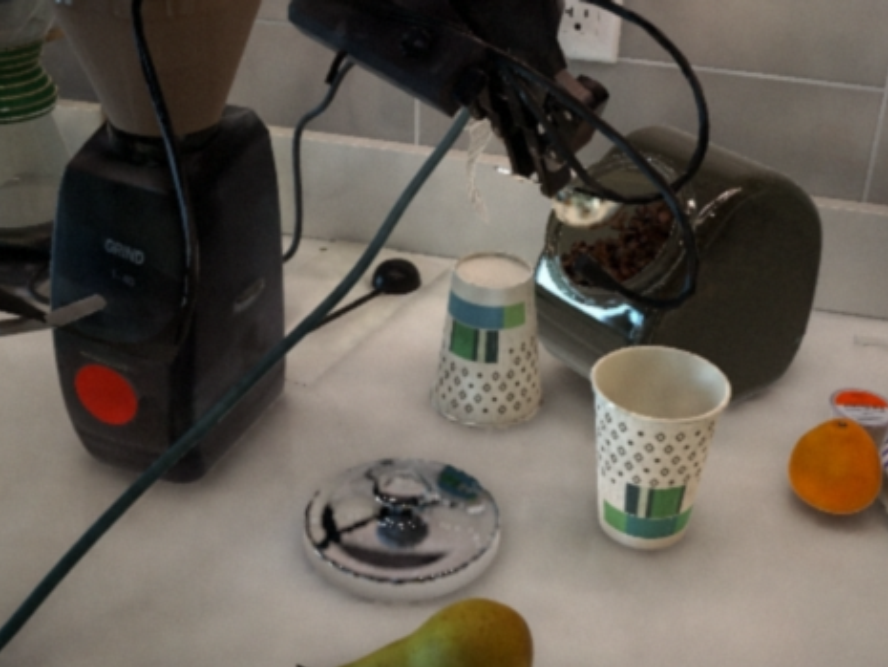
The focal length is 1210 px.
Q1. Camera-to-orange fruit at (839, 478) range? Report lengths in centimeters. Format: JSON
A1. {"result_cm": 81.8}

Q2. Tell me how wide the orange fruit at (839, 478) is. Report lengths in centimeters. Format: JSON
A2. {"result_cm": 6.2}

Q3. Compute the depth of the shiny round lid in camera coordinates. Report lengths in centimeters. Format: JSON
A3. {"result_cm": 76.8}

Q4. Would a ruler show the shiny round lid as wider than 8 centimeters? Format: JSON
A4. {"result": true}

